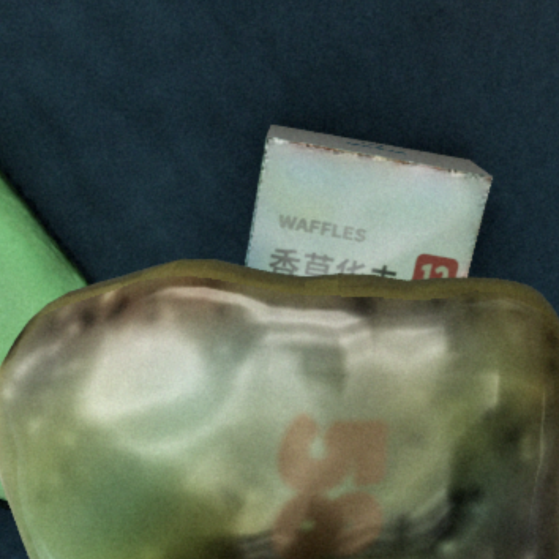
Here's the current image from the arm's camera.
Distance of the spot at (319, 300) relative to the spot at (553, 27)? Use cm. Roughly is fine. 34 centimetres
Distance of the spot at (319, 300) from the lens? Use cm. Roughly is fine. 7 centimetres
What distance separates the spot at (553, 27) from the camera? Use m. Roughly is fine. 0.37 metres
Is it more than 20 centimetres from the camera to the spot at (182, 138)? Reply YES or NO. YES
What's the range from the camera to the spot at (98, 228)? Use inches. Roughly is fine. 16 inches
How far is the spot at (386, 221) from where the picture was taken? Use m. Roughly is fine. 0.35 metres
